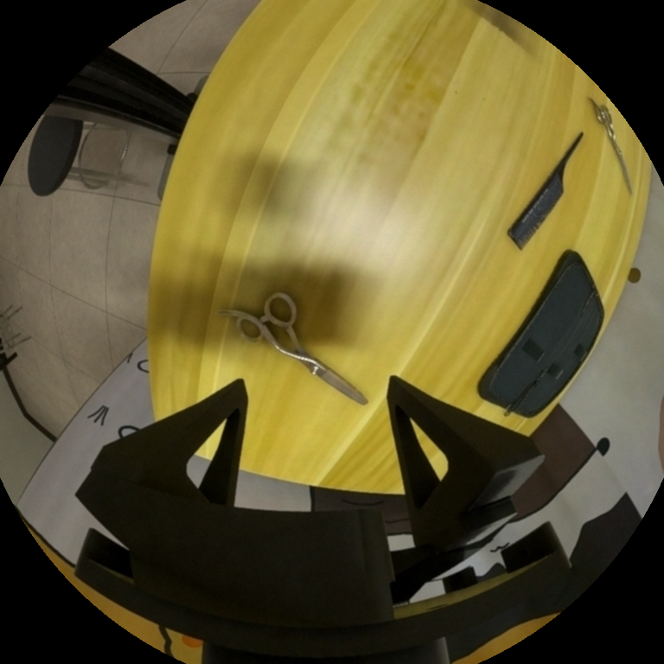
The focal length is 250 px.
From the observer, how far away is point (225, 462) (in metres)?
0.09

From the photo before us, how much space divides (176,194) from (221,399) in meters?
0.17

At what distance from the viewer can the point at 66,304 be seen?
88.6cm

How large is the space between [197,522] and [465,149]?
0.827ft

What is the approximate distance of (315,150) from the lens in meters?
0.15

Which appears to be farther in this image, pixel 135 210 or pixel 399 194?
pixel 135 210

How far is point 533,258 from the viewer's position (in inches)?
7.33

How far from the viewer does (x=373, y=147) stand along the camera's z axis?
0.15 metres

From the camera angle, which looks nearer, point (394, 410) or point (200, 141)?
point (394, 410)

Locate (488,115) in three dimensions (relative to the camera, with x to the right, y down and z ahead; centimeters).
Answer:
(13.4, -18.5, 12.5)

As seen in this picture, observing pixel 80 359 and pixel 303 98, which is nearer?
pixel 303 98

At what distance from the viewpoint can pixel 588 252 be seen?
17.9 cm

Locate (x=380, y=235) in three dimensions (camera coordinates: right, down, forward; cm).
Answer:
(3.7, -7.3, 17.8)

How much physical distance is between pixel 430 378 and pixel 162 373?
0.29 m

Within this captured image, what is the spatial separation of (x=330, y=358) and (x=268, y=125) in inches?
7.96

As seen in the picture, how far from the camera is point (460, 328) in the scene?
21.9 cm

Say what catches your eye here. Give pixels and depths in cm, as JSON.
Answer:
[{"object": "silver scissors", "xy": [348, 392], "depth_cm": 24.1}, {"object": "black scissor pouch", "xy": [561, 344], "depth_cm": 23.0}, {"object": "black tail comb", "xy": [536, 214], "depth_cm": 16.4}]

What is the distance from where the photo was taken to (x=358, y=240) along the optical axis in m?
0.18
